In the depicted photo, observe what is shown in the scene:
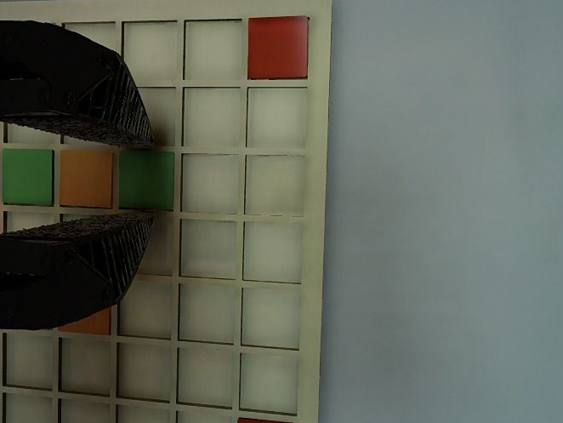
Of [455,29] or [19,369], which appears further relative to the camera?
[19,369]

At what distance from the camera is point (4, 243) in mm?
106

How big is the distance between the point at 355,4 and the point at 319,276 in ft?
0.382

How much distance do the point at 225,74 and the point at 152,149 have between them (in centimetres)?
4.6

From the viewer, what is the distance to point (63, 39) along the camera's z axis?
12.4cm

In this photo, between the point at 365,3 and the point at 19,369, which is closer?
the point at 365,3

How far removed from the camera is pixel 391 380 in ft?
0.633

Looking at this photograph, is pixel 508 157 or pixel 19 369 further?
pixel 19 369

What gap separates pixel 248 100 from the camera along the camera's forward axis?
0.637 feet

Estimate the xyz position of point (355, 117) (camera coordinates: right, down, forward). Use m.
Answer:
(0.032, -0.040, 0.189)

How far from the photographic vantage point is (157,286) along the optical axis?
206 millimetres

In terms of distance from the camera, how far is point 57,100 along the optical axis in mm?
122

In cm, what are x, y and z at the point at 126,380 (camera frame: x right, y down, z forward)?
(-7.2, 7.8, 21.1)

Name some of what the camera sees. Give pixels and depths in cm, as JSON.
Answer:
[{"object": "orange tile", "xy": [77, 168], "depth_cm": 20.5}, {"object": "green tile", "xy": [138, 174], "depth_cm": 20.0}, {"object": "red tile", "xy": [284, 60], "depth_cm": 18.7}]

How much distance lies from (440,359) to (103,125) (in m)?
0.161

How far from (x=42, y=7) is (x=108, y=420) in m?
0.194

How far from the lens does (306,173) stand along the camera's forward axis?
18.9cm

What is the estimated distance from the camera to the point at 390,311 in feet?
0.628
